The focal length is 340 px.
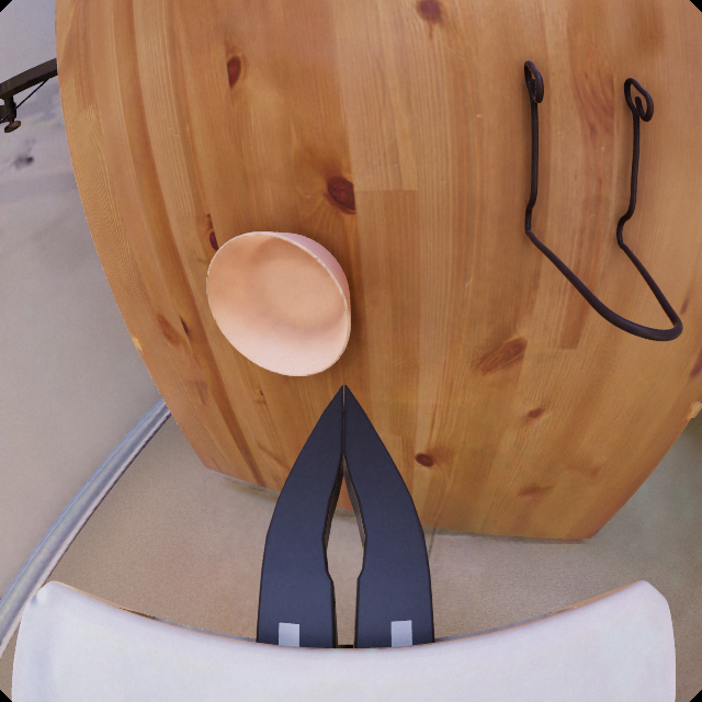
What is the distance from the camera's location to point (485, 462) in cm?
35.5

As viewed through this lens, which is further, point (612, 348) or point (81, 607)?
point (612, 348)

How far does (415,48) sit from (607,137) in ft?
0.46

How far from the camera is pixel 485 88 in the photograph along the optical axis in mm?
157

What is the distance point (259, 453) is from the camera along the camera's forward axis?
1.634 feet

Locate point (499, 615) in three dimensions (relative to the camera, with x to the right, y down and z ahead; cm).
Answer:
(22.7, 40.4, 36.4)

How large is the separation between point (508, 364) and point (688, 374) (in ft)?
0.65

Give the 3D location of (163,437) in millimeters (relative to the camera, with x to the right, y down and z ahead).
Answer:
(-473, 218, 741)

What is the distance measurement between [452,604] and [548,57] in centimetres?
64.2

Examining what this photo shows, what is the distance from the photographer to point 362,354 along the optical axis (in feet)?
1.04

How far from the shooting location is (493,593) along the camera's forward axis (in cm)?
39.8

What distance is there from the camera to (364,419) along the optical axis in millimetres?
118

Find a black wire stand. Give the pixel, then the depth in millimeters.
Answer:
[602, 309], 107 millimeters

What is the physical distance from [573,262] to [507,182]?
0.252 feet

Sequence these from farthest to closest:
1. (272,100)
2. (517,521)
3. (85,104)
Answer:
1. (517,521)
2. (85,104)
3. (272,100)

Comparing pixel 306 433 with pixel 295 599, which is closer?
pixel 295 599

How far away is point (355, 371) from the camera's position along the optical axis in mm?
332

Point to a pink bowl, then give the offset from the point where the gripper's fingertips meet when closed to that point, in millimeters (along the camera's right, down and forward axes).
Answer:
(292, 280), offset (-49, -82, 152)

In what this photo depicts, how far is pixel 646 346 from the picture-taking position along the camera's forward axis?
213 mm
